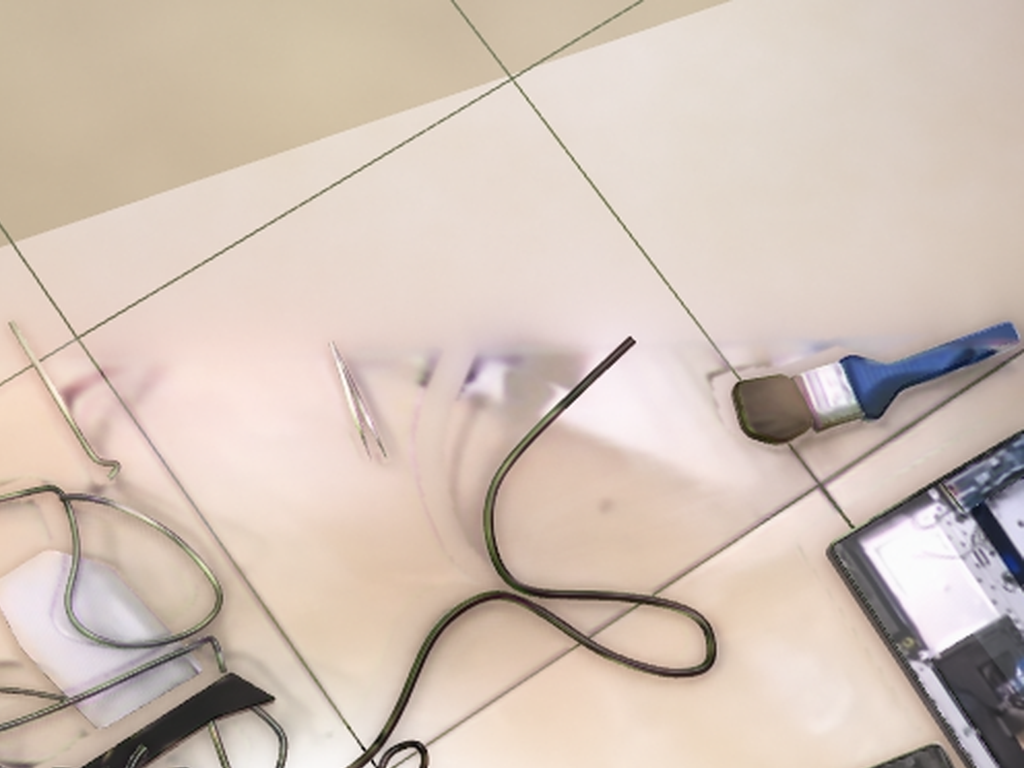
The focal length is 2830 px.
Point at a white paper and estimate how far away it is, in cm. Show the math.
Pixel: (25, 599)
Edge pixels: (5, 576), (127, 672)
Apparent size = √((127 − 5)² + (672 − 576)²) = 155 px
Real size ≈ 11.1 cm
Distance = focal length × real size ÷ apparent size = 2830 × 11.1 ÷ 155 = 202.7 cm
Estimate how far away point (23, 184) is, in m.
2.114
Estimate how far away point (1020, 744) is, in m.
2.011
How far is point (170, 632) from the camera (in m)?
2.003
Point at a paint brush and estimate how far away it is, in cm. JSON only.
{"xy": [861, 387], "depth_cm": 209.4}
